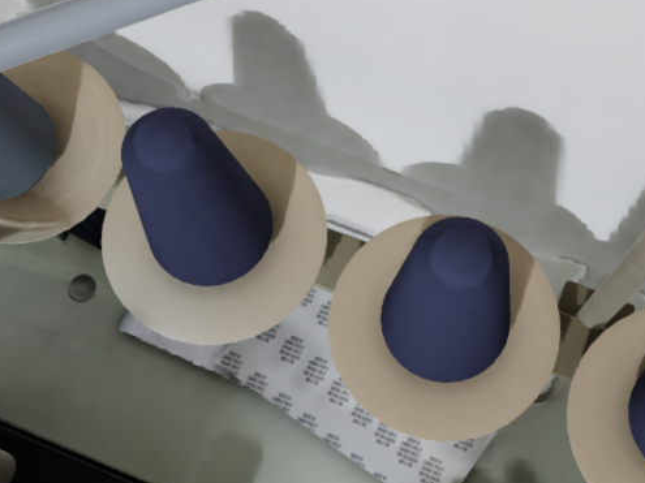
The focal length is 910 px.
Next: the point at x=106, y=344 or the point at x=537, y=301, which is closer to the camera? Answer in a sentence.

Checking the point at x=106, y=344 against the point at x=537, y=301, the one with less depth is the point at x=537, y=301.

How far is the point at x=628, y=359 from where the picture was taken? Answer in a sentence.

The point at x=628, y=359 has a depth from the camera of 50.2 cm.

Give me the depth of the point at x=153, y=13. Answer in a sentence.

The point at x=153, y=13 is at a depth of 12.9 cm.

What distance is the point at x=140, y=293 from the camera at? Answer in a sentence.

From where the picture was taken, the point at x=140, y=293 is about 53.4 cm away.

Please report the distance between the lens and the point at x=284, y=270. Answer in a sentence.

From where the picture was taken, the point at x=284, y=270 is about 53.2 cm away.

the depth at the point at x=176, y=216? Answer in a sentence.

From the lens, the point at x=176, y=216 is about 44.2 cm away.

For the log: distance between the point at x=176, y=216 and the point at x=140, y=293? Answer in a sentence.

The distance from the point at x=176, y=216 to the point at x=140, y=293 is 10.7 cm.

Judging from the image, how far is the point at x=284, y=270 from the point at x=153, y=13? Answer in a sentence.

The point at x=284, y=270 and the point at x=153, y=13 are 40.6 cm apart.

